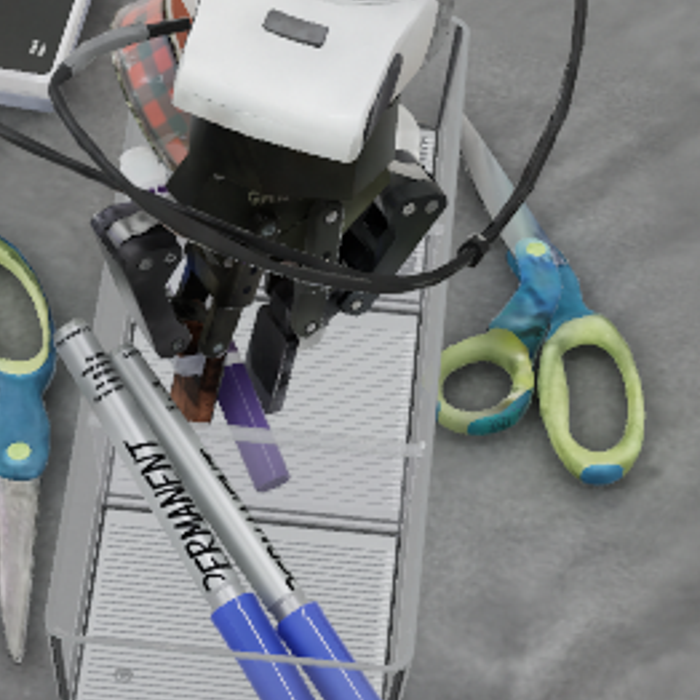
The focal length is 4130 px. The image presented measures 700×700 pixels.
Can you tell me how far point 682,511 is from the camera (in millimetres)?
1526

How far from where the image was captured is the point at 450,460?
5.050 ft

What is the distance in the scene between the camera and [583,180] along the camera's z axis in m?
1.645

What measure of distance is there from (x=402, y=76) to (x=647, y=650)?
238 millimetres

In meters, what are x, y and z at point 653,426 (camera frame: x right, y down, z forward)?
(0.114, 0.029, 1.557)

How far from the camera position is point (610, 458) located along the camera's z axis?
1.528 metres

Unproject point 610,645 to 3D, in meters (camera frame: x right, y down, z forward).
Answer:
(0.093, 0.105, 1.478)

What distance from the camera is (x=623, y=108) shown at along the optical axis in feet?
5.497

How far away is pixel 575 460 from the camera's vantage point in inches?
60.12

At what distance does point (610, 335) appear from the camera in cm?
157.2

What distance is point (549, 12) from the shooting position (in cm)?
171.2
